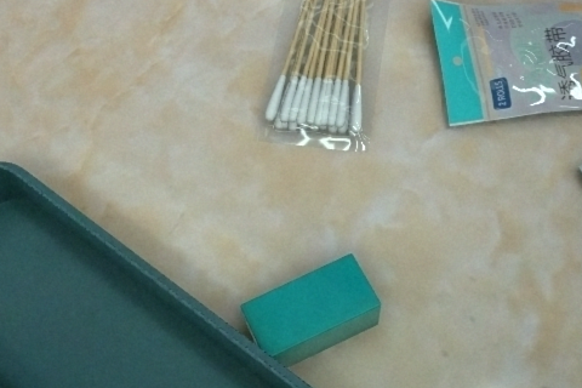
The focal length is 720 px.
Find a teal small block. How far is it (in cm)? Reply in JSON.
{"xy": [312, 306], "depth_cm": 29.0}
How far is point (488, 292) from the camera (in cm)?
30.9
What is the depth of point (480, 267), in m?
0.315
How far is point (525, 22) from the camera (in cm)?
36.0
